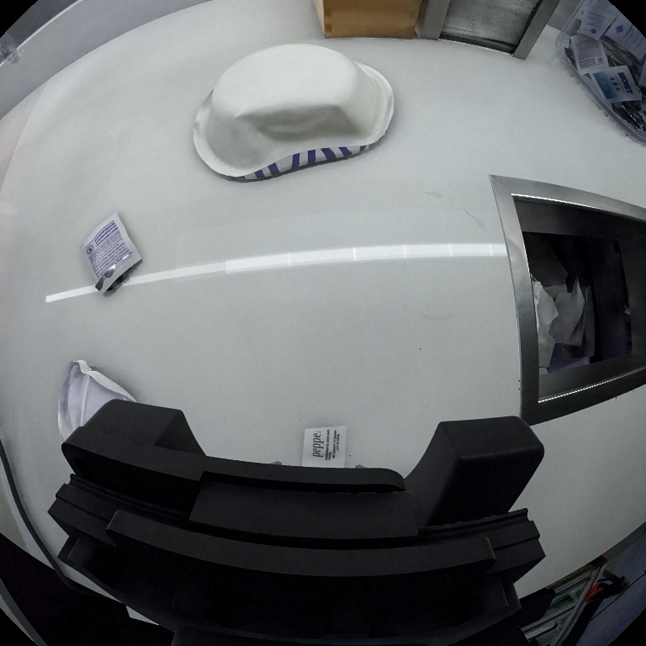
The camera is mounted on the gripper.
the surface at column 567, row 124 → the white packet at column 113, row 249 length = 17 inches.
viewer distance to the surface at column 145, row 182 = 7 inches.
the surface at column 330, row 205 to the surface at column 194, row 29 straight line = 13 inches.
